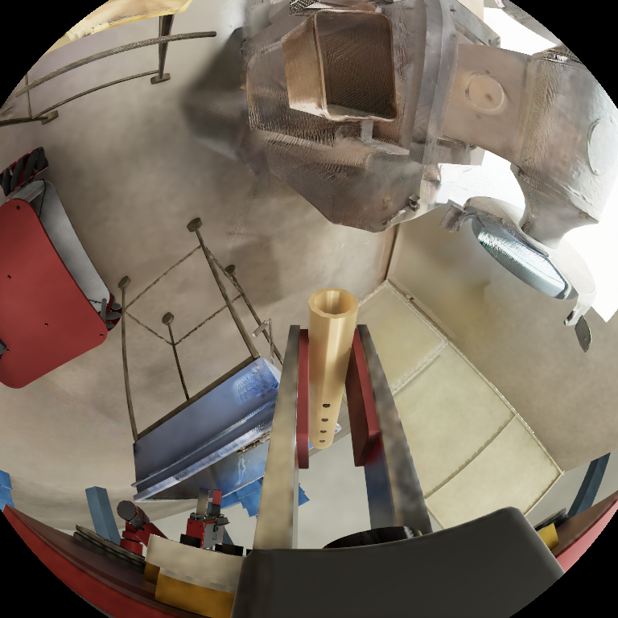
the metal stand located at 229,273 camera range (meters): 1.092
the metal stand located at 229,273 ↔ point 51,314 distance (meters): 0.760
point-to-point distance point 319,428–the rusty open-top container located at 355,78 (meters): 0.481
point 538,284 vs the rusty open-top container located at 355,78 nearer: point 538,284
